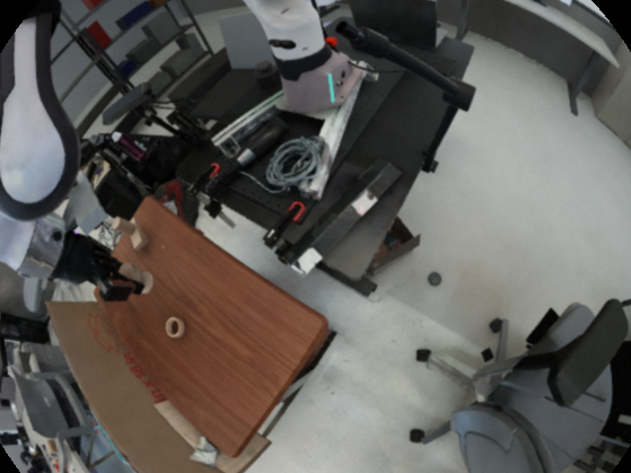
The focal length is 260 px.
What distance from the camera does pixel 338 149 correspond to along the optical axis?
0.55m

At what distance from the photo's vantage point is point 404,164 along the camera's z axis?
1.704ft

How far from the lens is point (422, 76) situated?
243 mm

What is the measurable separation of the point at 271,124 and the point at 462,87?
0.43 m

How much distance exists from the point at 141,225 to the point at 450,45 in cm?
117.7

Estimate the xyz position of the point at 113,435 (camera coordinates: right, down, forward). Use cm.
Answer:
(-34.9, 33.4, 24.2)

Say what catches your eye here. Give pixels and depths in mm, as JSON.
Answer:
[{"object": "corded black cylinder", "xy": [250, 151], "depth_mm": 559}, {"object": "long dark angled strip", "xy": [304, 251], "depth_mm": 479}]

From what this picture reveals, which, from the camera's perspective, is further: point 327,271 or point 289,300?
point 327,271

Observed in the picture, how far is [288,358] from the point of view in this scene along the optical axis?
0.40 meters

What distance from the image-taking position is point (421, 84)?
60.6 centimetres

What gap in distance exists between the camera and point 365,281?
1.12 metres

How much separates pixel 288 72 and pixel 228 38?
1.13 meters

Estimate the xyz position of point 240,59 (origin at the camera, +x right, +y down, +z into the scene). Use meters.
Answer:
(-0.436, -1.050, 1.217)

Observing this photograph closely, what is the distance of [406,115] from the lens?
569 mm

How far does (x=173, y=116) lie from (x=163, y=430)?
872mm

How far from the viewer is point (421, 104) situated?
22.67 inches

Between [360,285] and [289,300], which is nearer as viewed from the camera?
[289,300]

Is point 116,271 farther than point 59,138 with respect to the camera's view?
Yes
